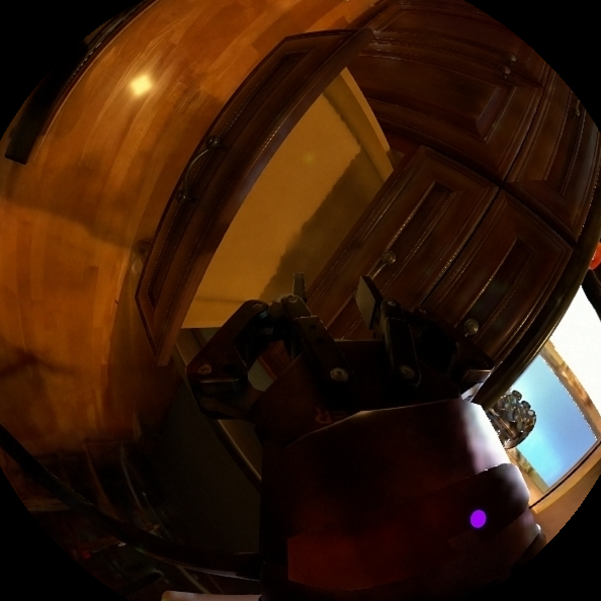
From the viewpoint of this photo, the point at (538, 270) is 0.222 meters away.
The point at (256, 199) has a depth from the camera of 0.355 meters.
The point at (525, 271) has a depth from the camera of 0.236 meters.
Between the point at (266, 193) and the point at (422, 392), the distance is 0.366 meters.
From where the picture was taken, the point at (422, 392) is about 0.075 meters away.
From where the picture was taken, the point at (266, 193) is about 0.359 meters away.
From the viewpoint of this photo, the point at (359, 333) is 0.385 meters away.
